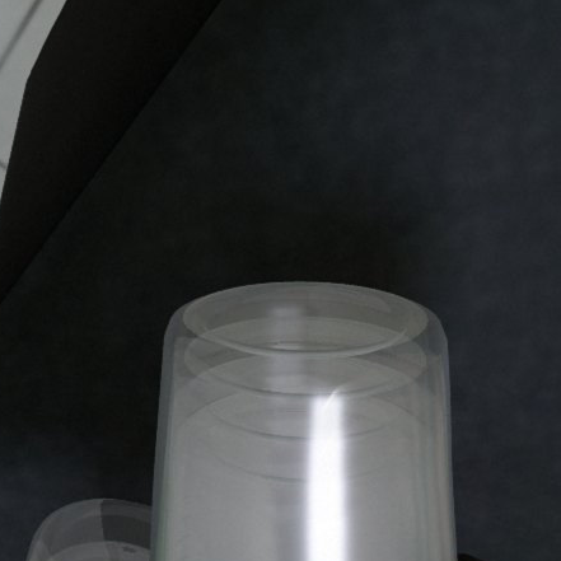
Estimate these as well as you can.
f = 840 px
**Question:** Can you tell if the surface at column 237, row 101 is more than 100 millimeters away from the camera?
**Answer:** Yep.

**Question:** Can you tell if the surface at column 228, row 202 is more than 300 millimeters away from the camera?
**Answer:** Nope.

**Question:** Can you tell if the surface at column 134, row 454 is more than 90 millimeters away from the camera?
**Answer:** Yep.

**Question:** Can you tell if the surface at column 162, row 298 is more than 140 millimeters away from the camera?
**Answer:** Yep.

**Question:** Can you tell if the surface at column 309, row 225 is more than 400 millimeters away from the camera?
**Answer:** Nope.

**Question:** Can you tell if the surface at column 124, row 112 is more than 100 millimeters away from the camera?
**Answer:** Yep.

